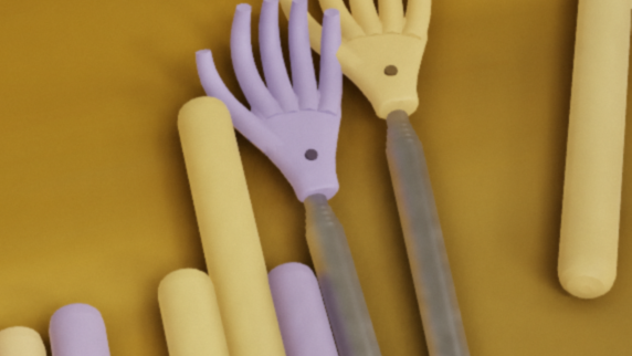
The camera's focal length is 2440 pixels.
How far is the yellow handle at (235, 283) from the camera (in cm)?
54.2
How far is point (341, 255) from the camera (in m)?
0.564
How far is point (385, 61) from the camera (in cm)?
60.1
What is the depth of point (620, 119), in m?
0.589
